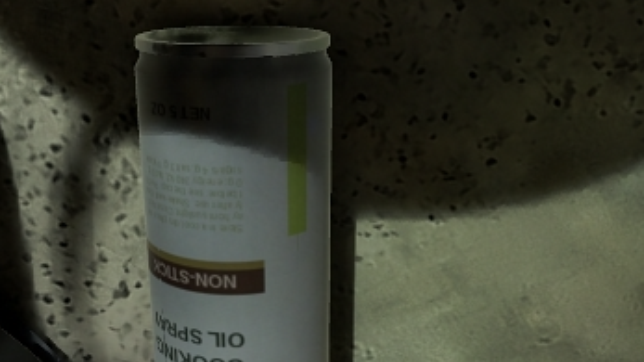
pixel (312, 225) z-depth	19.9cm
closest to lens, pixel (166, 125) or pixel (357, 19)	pixel (166, 125)
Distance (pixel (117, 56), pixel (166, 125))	5.7cm
